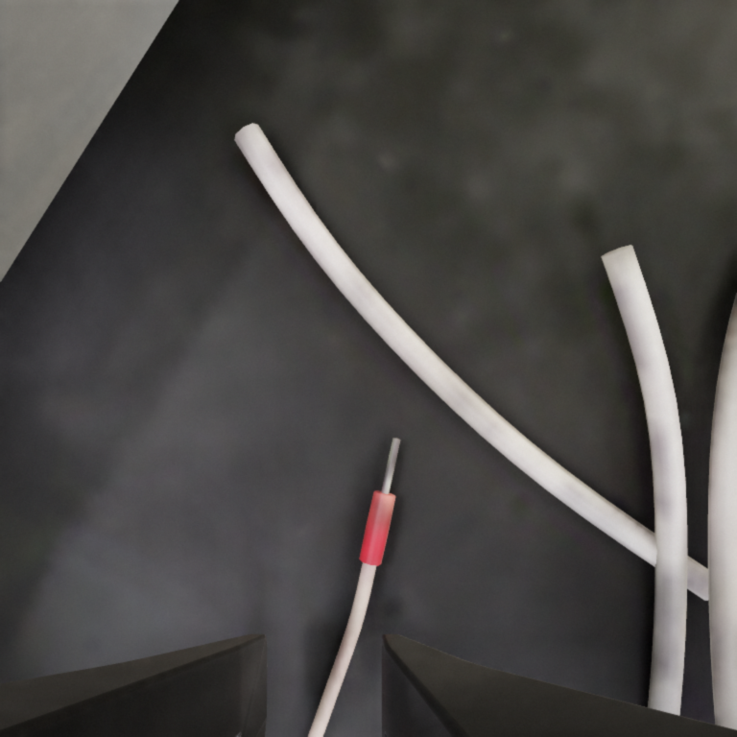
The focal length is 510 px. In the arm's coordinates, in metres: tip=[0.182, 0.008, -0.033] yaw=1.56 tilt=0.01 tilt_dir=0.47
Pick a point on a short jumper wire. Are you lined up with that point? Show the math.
Short jumper wire: at (372, 558)
Spot straight below the gripper: (329, 642)
Offset right in the picture ≈ 0.008 m
Offset up in the picture ≈ 0.016 m
Picture right, in the arm's axes = (cos(yaw), sin(yaw)) = (cos(1.56), sin(1.56)) = (0.011, 1.000)
Picture up, in the arm's axes = (-sin(yaw), cos(yaw)) = (-1.000, 0.011)
Move = offset right · picture right + offset up · picture up = 0.008 · (0.011, 1.000) + 0.016 · (-1.000, 0.011) = (-0.016, 0.008) m
Target = tip + move = (0.182, 0.008) + (-0.016, 0.008) = (0.166, 0.016) m
Distance to move = √((-0.016)² + 0.008²) = 0.018 m
Lined up (within 0.02 m)? 0.018 < 0.02, so yes
